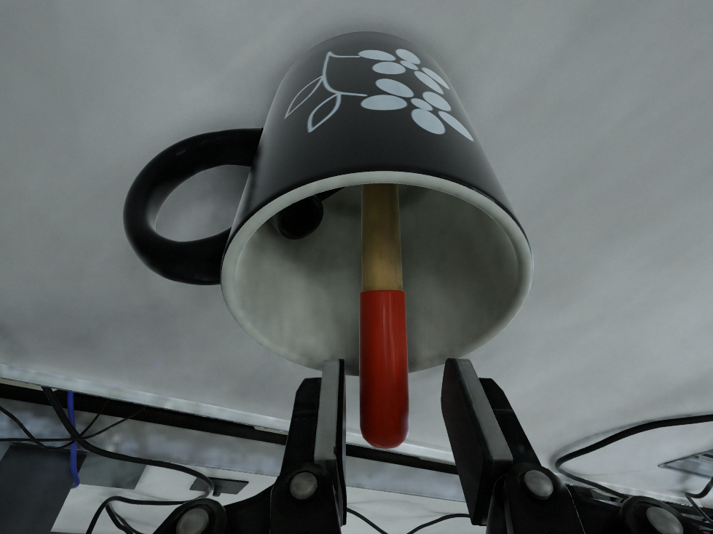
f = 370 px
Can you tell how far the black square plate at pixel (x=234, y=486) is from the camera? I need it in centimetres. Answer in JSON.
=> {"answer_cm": 57.7}
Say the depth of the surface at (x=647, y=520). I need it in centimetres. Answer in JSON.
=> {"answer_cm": 6.5}
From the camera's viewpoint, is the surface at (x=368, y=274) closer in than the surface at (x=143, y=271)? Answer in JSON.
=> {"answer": true}
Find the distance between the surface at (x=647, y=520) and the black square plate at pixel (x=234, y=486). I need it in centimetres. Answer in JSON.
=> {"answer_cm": 64.1}
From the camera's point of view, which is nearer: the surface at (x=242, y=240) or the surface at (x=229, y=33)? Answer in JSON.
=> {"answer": "surface at (x=242, y=240)"}
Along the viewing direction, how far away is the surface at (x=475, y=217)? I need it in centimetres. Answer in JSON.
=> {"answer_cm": 13.2}
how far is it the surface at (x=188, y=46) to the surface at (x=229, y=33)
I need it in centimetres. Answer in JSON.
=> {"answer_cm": 1.7}
